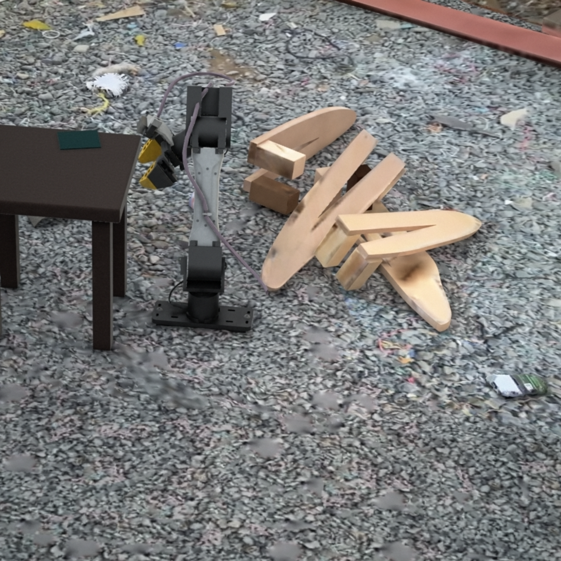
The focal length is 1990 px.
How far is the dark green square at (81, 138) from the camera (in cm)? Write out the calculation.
Physical size ≈ 8.0 cm
Edge pixels: (58, 140), (99, 138)
Size in pixels = √((99 − 58)² + (140 − 138)²) = 41 px
Distance from the camera = focal length × physical size ÷ size in pixels = 1990 × 8.0 ÷ 41 = 388.3 cm
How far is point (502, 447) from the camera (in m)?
3.723
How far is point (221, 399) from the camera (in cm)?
376.4
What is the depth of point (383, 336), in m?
4.000
